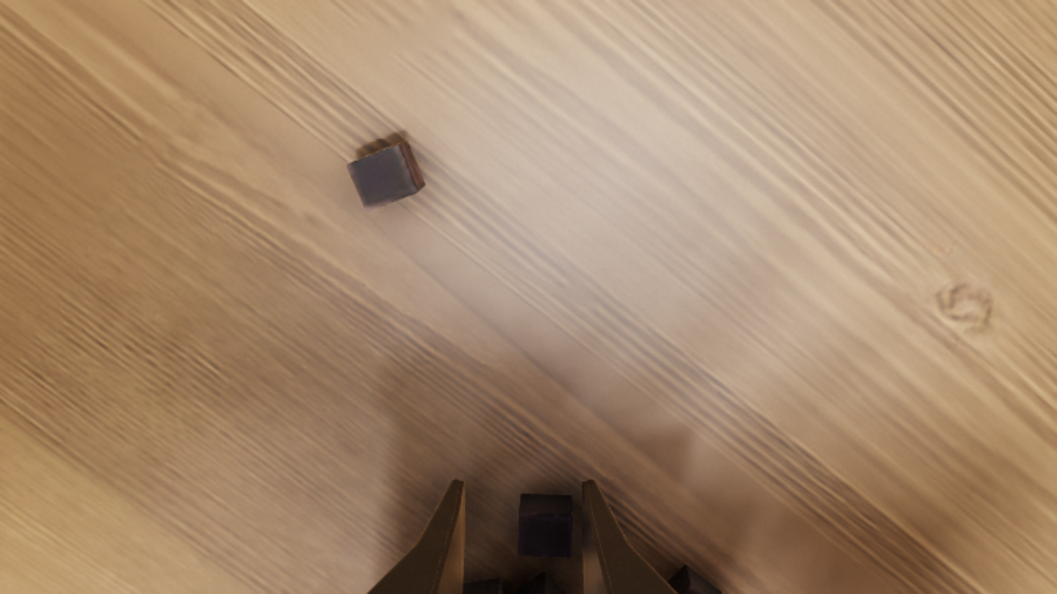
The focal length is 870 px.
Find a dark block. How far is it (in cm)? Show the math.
Pixel: (397, 169)
Edges: (355, 188), (416, 164)
Span in pixels = sqrt((416 - 355)^2 + (188 - 164)^2) = 66 px
Actual span ≈ 1.4 cm
Depth = focal length * actual span / span in pixels = 870 * 1.4 / 66 = 18.5 cm
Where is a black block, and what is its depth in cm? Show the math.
Pixel: (552, 525)
Edges: (544, 556), (546, 495)
Span in pixels = sqrt((546 - 544)^2 + (556 - 495)^2) = 61 px
Actual span ≈ 1.4 cm
Depth = focal length * actual span / span in pixels = 870 * 1.4 / 61 = 20.0 cm
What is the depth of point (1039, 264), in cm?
18.6
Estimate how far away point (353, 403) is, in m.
0.201
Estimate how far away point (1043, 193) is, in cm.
18.2
